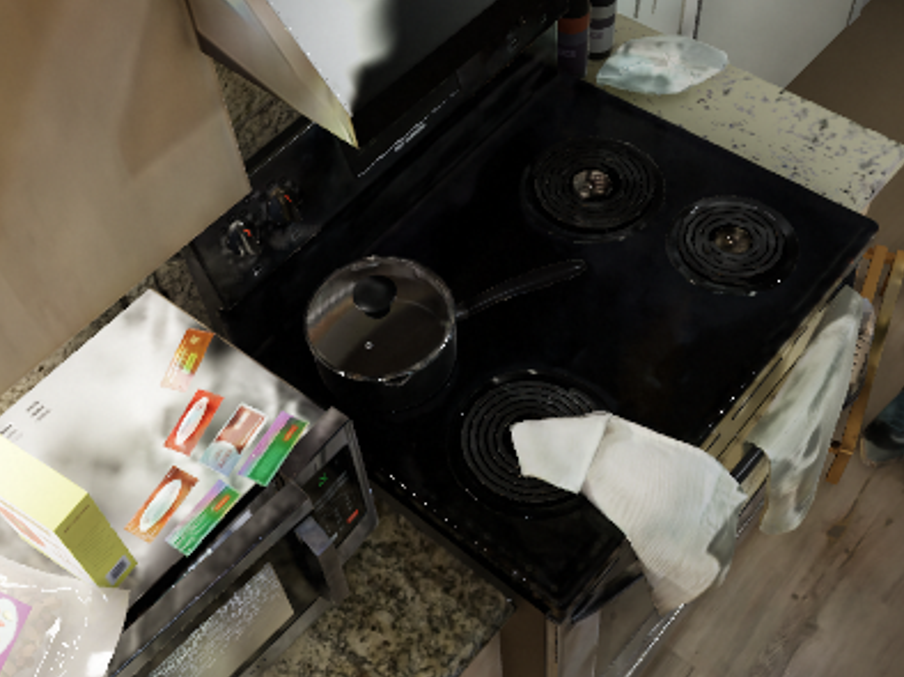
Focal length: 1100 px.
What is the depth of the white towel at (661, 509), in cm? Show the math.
True size ≈ 28.6 cm
Endpoints: (572, 417), (727, 577)
Size in pixels = sqrt((727 - 572)^2 + (577 - 417)^2) = 223 px
Depth = focal length * true size / size in pixels = 1100 * 28.6 / 223 = 141.1 cm
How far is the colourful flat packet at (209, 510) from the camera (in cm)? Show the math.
True size ≈ 8.7 cm
Endpoints: (176, 548), (231, 486)
Size in pixels = sqrt((231 - 176)^2 + (548 - 486)^2) = 83 px
Depth = focal length * true size / size in pixels = 1100 * 8.7 / 83 = 115.3 cm
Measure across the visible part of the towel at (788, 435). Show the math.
True size ≈ 38.2 cm
Endpoints: (759, 529), (831, 300)
Size in pixels = sqrt((831 - 759)^2 + (529 - 300)^2) = 240 px
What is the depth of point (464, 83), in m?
1.607
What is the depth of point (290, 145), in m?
1.420
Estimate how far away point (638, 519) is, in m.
1.354
